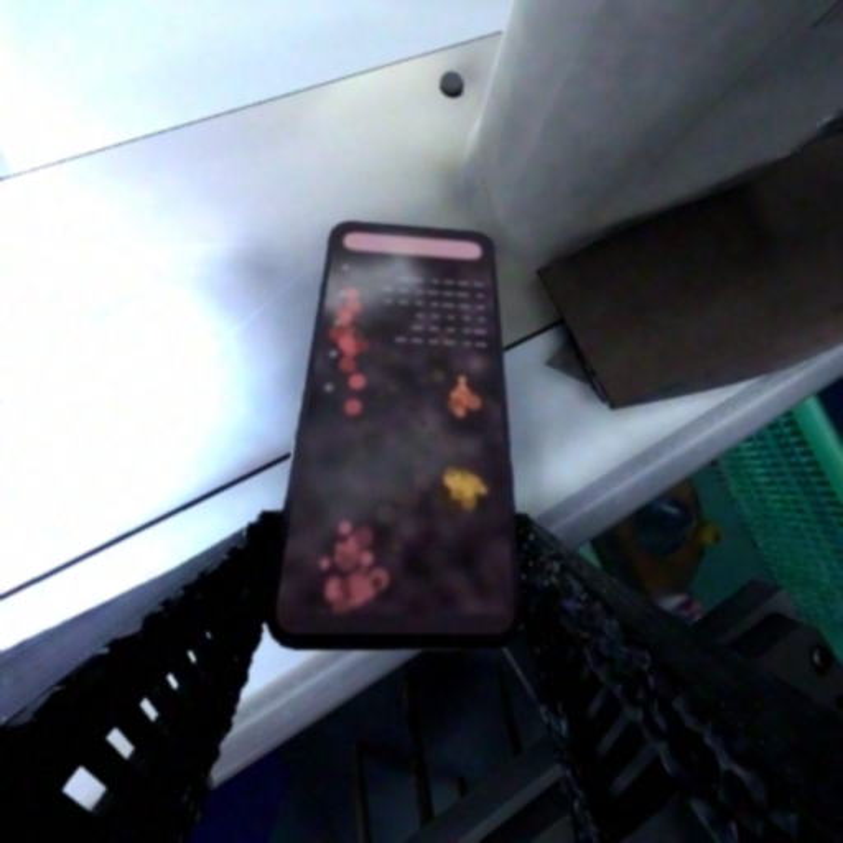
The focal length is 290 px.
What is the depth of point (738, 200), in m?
0.163
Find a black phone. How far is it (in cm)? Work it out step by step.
Location: (379, 419)
Edges: (394, 224), (394, 650)
Size in the image = 650 - 224 = 426 px
Physical size ≈ 16.0 cm
Distance = focal length * physical size / size in the image = 290 * 16.0 / 426 = 10.9 cm
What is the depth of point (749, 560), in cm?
53.1
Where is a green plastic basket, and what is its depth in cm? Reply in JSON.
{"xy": [824, 440], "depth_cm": 41.1}
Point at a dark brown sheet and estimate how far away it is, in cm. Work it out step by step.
Location: (730, 264)
Edges: (689, 202), (755, 349)
Size in the image = sqrt((755 - 689)^2 + (349 - 202)^2) = 161 px
Physical size ≈ 8.6 cm
Distance = focal length * physical size / size in the image = 290 * 8.6 / 161 = 15.5 cm
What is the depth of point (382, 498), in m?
0.095
